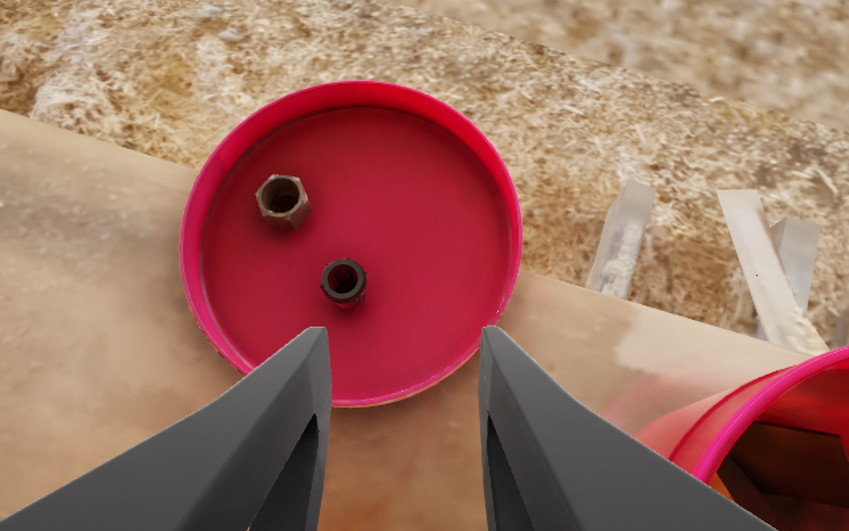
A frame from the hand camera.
TCP advance needed to reach the spot at pixel (x=342, y=153) (inches) = 5.9
forward gap from fingertips along the gripper's axis to the spot at pixel (x=787, y=418) (inches) = 2.9
offset to the spot at pixel (x=683, y=437), gripper frame (inches) = 2.5 right, 1.7 down and 0.9 forward
the small dark bushing at (x=333, y=276) offset from gripper (L/R) (inches) = 1.1 left
horizontal and vertical TCP correction for the spot at pixel (x=787, y=418) (inches) = 4.9 right and 3.4 down
TCP lateral offset to the spot at pixel (x=342, y=153) (inches) = 1.1 left
the small dark bushing at (x=333, y=276) offset from fingertips along pointing direction (inches) = 4.1
